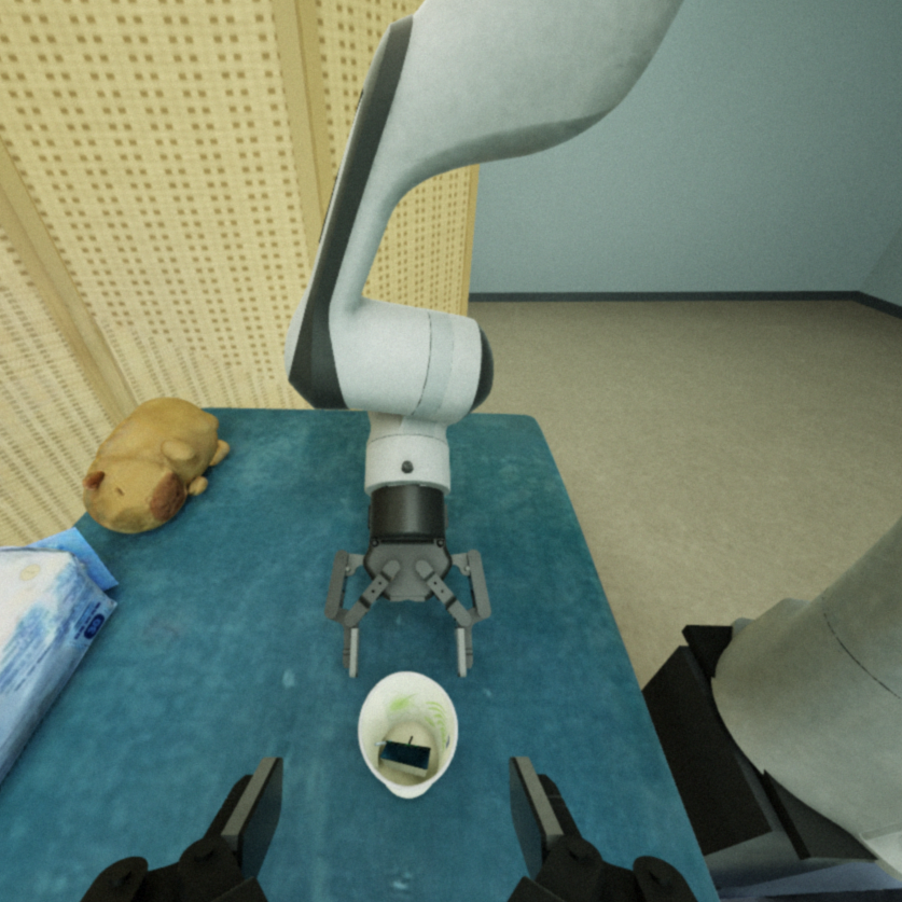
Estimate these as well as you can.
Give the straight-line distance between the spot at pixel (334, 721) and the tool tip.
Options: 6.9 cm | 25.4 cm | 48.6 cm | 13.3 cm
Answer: 25.4 cm
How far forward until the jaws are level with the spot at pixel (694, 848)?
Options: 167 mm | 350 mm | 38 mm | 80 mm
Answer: 167 mm
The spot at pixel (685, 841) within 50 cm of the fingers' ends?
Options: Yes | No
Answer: Yes
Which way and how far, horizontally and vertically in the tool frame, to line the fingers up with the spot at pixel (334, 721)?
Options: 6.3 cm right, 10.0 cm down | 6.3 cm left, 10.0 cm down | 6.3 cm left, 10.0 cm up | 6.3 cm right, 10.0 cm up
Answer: 6.3 cm left, 10.0 cm down
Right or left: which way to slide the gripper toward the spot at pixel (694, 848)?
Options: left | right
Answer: right
